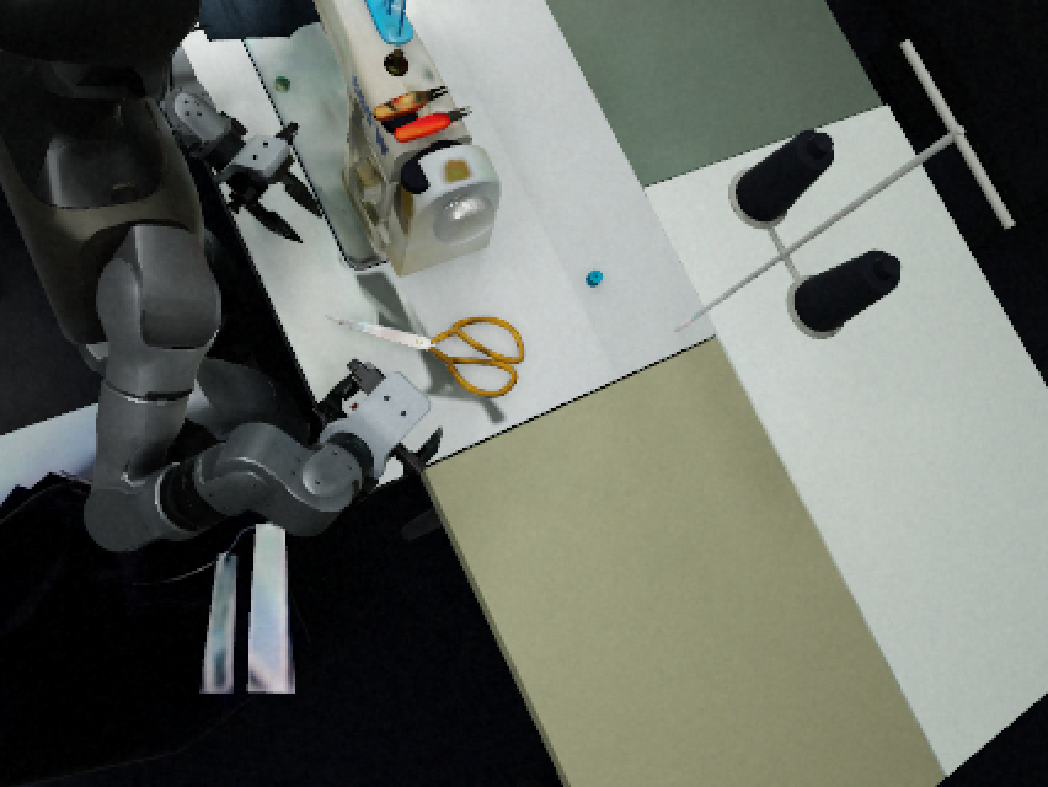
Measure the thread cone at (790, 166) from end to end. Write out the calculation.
Real span ~ 11.8 cm
Edge pixels: (745, 212), (825, 132)
Span in pixels = sqrt((825 - 745)**2 + (212 - 132)**2) = 113 px
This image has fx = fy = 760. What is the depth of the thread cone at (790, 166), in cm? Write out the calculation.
Depth = focal length * real span / span in pixels = 760 * 11.8 / 113 = 79.4 cm
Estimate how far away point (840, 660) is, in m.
1.06
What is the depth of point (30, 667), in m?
0.94
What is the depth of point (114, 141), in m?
0.59
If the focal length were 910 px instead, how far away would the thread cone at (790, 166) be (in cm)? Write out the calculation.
Depth = focal length * real span / span in pixels = 910 * 11.8 / 113 = 95.0 cm
